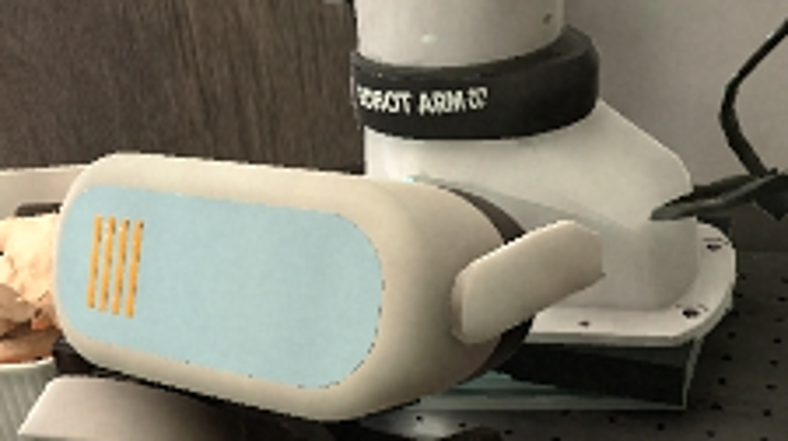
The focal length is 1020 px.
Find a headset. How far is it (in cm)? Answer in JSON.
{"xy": [372, 253], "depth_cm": 31.5}
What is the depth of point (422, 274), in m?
0.315
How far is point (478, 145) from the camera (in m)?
0.531
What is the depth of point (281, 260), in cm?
32.9
